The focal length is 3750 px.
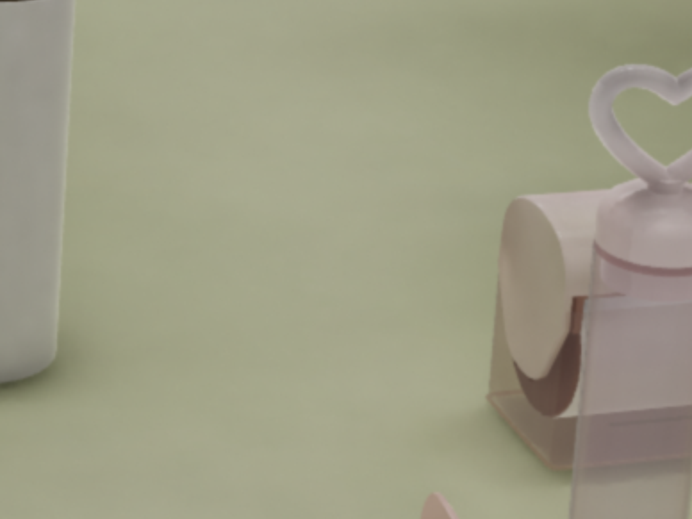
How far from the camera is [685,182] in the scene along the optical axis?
63.7 centimetres

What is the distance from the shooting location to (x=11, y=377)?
927mm

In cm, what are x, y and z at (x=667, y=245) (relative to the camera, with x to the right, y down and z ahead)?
(5.3, -0.2, 62.4)

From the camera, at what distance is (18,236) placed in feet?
2.99

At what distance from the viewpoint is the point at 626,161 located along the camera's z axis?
0.63m

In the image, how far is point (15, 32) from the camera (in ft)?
2.92

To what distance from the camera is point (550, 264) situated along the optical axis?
89.5cm

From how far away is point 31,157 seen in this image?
905 mm

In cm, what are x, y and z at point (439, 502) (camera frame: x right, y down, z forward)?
(2.0, 5.2, 80.1)

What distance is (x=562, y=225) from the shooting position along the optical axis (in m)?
0.89

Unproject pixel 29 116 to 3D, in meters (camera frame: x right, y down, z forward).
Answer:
(-0.076, -0.034, 0.900)

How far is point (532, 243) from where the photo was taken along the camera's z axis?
904mm
